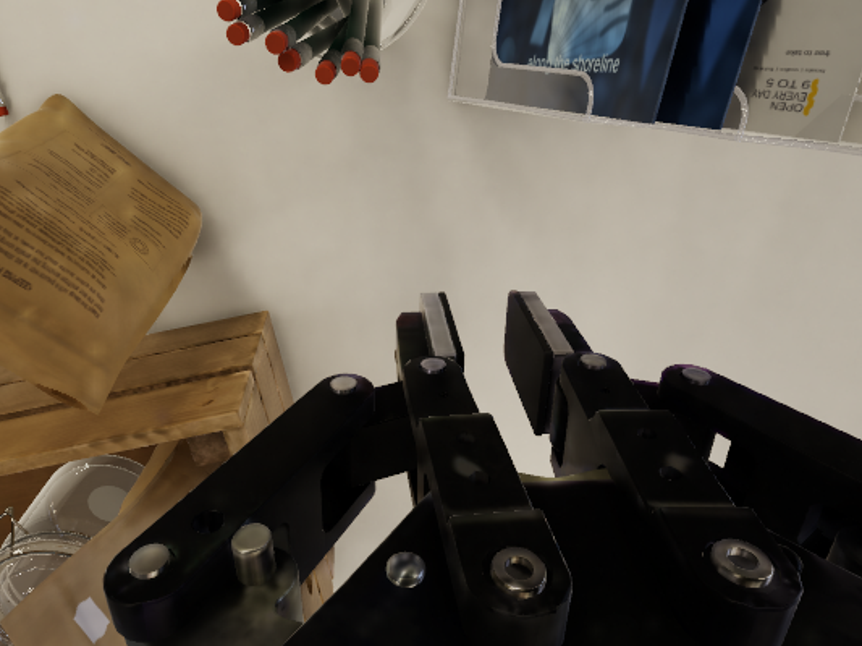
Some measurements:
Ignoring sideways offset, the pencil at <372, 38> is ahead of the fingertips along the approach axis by ten centimetres.
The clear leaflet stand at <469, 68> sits twenty-four centimetres from the gripper's fingertips.
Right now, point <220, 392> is nineteen centimetres from the gripper tips.
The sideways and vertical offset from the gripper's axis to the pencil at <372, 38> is three centimetres to the left and seven centimetres up.
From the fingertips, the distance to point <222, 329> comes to twenty-seven centimetres.
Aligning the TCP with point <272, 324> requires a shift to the left.
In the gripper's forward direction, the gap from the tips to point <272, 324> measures twenty-four centimetres.
